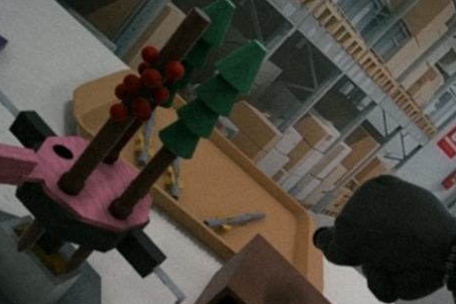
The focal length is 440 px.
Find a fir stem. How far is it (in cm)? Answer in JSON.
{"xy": [226, 87], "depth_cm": 23.5}
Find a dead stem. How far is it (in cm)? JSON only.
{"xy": [148, 130], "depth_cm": 61.9}
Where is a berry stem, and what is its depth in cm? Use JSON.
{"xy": [91, 156], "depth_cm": 24.4}
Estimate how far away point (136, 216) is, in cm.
28.7
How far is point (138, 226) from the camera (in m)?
0.288
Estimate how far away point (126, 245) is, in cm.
28.4
